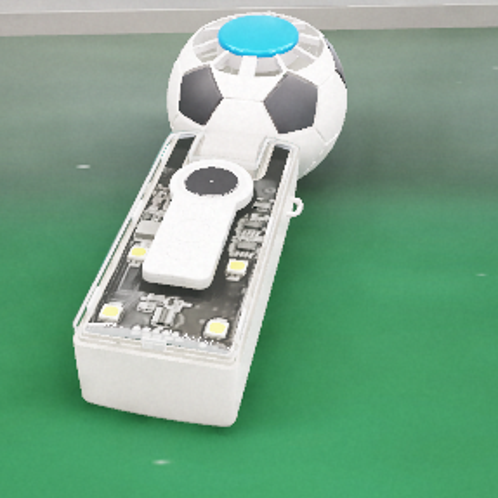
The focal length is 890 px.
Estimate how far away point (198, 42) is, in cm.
32.1
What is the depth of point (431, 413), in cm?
23.5
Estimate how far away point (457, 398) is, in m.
0.24
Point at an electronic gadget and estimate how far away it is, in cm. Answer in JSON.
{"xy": [184, 304], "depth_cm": 22.1}
